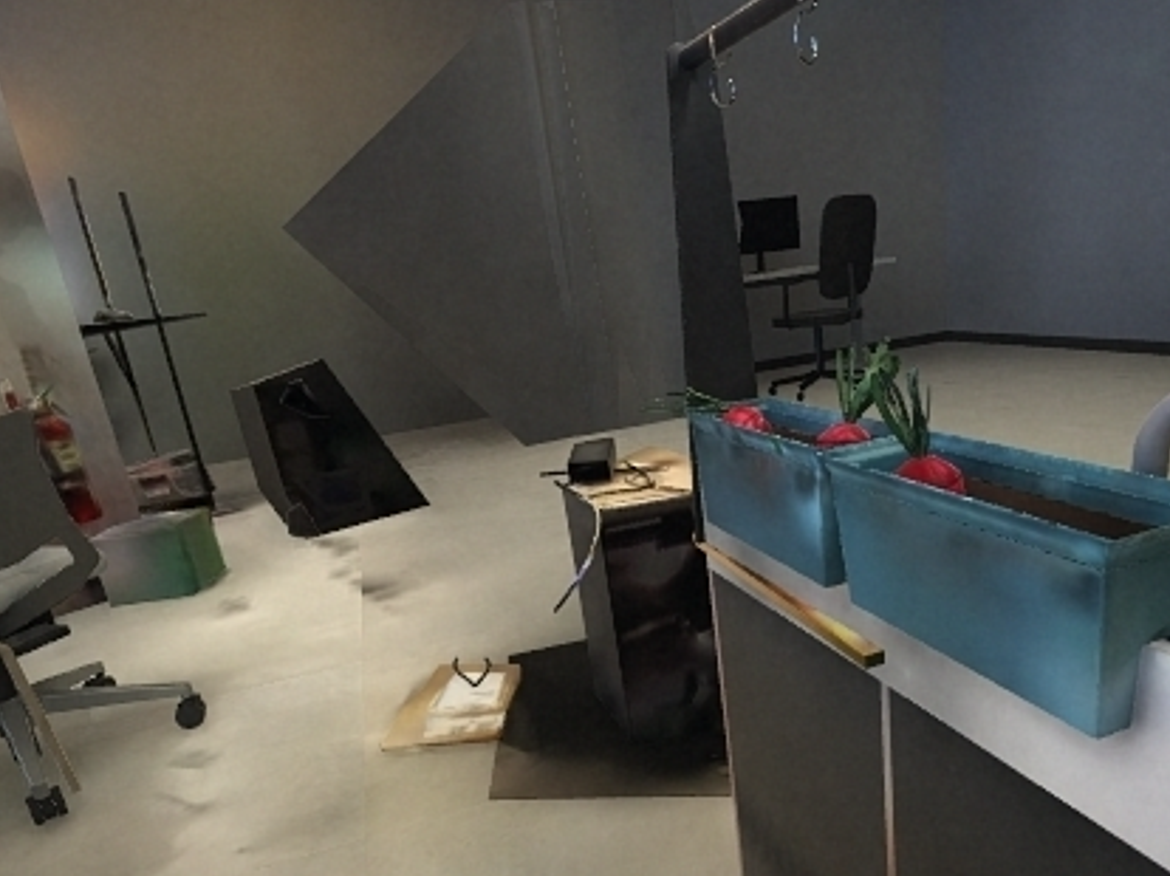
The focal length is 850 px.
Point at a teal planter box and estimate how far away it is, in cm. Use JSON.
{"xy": [1041, 541], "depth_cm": 44.2}
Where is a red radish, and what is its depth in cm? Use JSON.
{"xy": [917, 442], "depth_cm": 57.2}
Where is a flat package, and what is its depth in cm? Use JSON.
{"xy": [450, 699], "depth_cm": 191.1}
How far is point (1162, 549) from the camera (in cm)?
41.9
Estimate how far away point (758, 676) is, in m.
0.942
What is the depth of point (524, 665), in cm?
205.0
